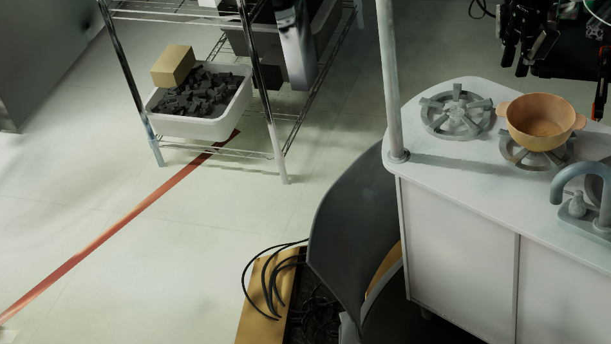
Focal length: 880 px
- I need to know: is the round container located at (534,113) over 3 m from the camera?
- No
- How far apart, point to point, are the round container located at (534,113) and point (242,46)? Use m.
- Roughly 1.81 m in a straight line.
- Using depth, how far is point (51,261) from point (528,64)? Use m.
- Looks like 1.86 m.
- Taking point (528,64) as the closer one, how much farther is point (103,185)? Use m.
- Point (103,185) is farther by 1.58 m.
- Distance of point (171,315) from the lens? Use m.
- Its depth is about 2.59 m.
